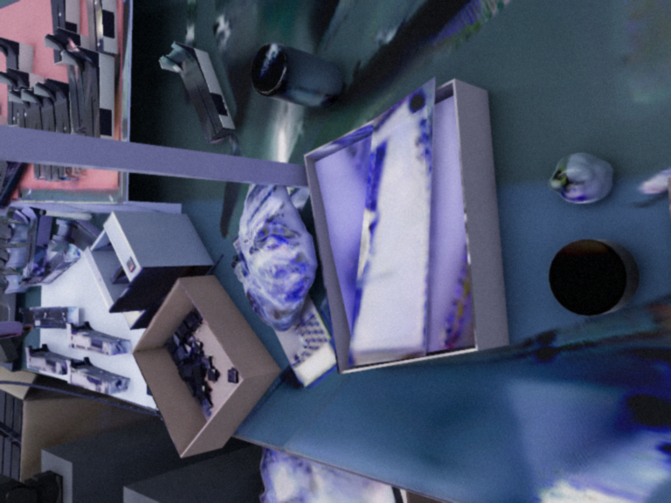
The shallow open box at (x=480, y=268) is how far from the camera? It's 0.714 meters away.
The brown cardboard box at (x=186, y=416) is how far from the camera? It's 1.083 meters away.
Point (x=588, y=33) is how far from the camera? It's 0.690 meters away.
Point (x=646, y=35) is how far from the camera? It's 0.653 meters away.
